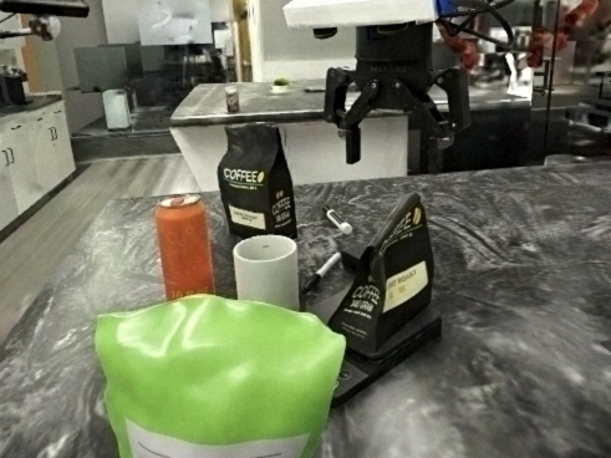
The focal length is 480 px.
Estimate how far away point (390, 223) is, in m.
0.513
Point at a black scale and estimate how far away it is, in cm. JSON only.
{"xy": [371, 367], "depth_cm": 50.9}
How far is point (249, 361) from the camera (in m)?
0.282
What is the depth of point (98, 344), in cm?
30.1
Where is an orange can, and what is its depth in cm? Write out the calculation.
Position in the image: (186, 276)
Edge pixels: (159, 250), (210, 243)
Apparent size = sqrt((210 - 159)**2 + (250 - 243)**2) = 51 px
Physical size ~ 6.4 cm
Distance from the camera = focal length * physical size / apparent size = 480 * 6.4 / 51 = 60.2 cm
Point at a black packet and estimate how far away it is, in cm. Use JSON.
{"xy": [380, 283], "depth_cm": 50.0}
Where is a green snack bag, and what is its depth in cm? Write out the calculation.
Position in the image: (187, 400)
Edge pixels: (107, 383), (335, 383)
Apparent size = 335 - 107 = 228 px
Physical size ~ 14.5 cm
Distance from the camera = focal length * physical size / apparent size = 480 * 14.5 / 228 = 30.5 cm
